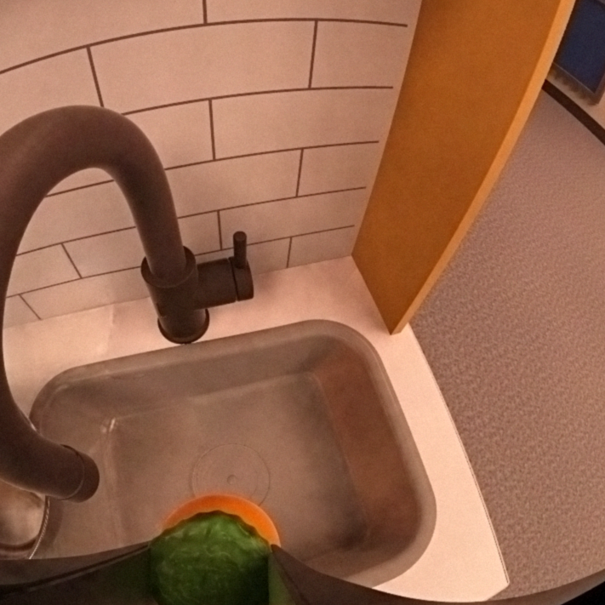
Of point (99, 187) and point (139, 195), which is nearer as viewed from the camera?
point (139, 195)

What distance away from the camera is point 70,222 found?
0.181 meters

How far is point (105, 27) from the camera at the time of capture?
0.107m

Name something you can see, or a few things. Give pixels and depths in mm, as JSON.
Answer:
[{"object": "tap lever", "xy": [246, 286], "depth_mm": 224}, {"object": "carrot", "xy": [210, 577], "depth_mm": 68}]

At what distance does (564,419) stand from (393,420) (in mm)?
1058

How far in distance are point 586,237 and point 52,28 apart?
1.931 m

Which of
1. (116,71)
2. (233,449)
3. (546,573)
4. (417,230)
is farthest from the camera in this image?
(546,573)

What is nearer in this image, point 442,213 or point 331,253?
point 442,213

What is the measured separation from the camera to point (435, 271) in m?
0.207

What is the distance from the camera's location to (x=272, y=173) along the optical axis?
207 mm

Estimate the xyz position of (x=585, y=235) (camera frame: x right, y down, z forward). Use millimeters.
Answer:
(1317, -289, 1409)

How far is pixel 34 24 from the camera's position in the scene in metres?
0.091

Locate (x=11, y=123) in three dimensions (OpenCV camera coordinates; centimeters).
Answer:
(-12.7, -8.0, 12.0)

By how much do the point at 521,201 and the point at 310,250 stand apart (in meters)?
1.562

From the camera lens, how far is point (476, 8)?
113 millimetres

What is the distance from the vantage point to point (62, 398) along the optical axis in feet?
0.710

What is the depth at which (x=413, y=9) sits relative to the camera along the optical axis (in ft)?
0.467

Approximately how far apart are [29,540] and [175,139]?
0.814ft
